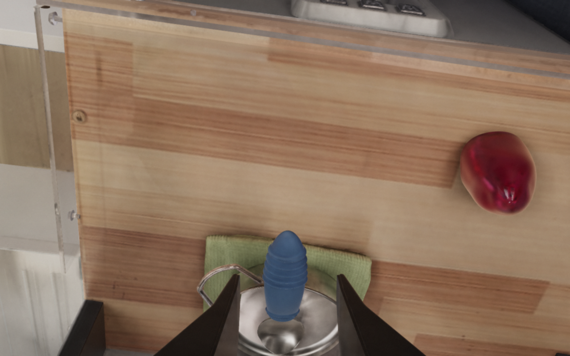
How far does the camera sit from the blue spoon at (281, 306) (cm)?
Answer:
29.6 cm
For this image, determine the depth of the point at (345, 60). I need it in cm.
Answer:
27.2 cm
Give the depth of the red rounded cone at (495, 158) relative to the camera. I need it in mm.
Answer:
271 mm
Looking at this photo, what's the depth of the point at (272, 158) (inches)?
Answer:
11.9 in
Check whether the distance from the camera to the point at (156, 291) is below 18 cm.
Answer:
Nope
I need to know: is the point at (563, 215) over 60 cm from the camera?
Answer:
Nope
